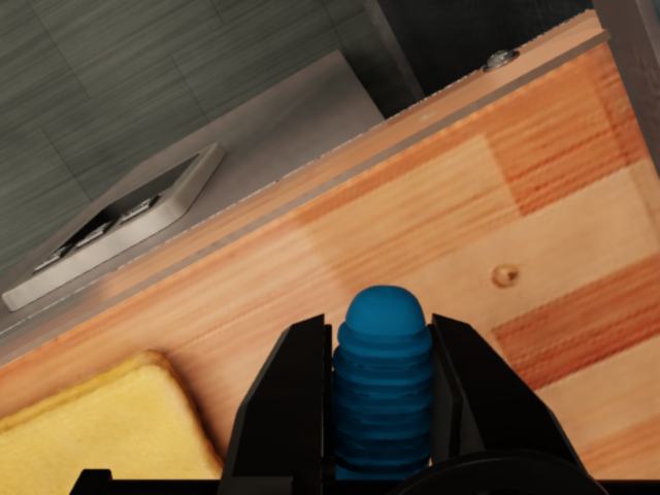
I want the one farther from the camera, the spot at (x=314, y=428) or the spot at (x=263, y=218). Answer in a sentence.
Of the spot at (x=314, y=428) and the spot at (x=263, y=218), the one with the larger depth is the spot at (x=263, y=218).
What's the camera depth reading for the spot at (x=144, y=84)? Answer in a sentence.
The depth of the spot at (x=144, y=84) is 89.3 cm.
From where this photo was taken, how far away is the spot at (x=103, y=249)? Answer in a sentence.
The spot at (x=103, y=249) appears at a camera distance of 30.5 cm.
